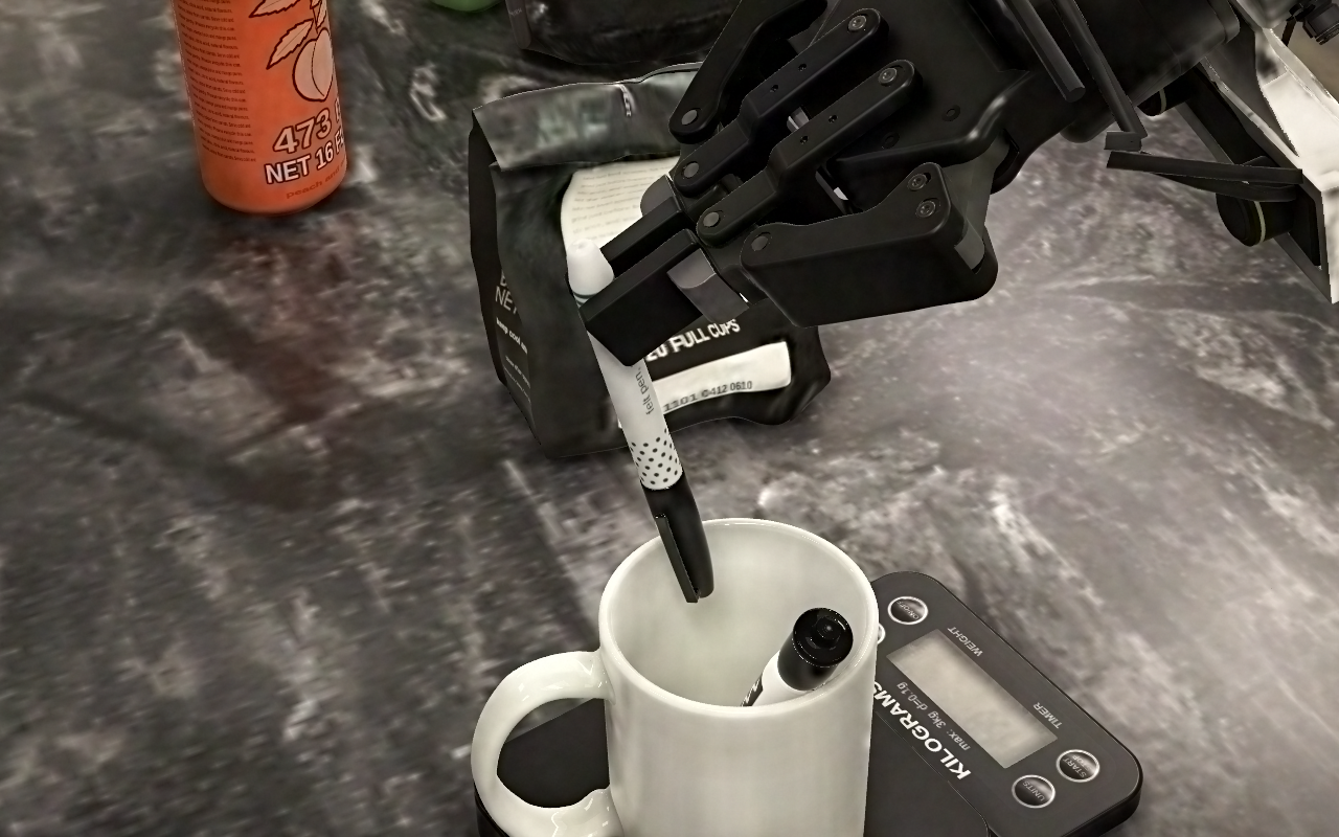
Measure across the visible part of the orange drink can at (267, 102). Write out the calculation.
Actual size ≈ 6.5 cm
Edges: (190, 112), (337, 93)
Apparent size = √((337 − 190)² + (112 − 93)²) = 148 px
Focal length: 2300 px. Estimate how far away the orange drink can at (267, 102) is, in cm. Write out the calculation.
Depth = focal length × actual size ÷ apparent size = 2300 × 6.5 ÷ 148 = 101.0 cm
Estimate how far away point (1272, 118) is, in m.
0.591
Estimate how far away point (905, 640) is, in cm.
81.1
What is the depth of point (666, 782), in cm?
66.6
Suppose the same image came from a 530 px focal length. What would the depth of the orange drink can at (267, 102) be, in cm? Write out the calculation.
Depth = focal length × actual size ÷ apparent size = 530 × 6.5 ÷ 148 = 23.3 cm
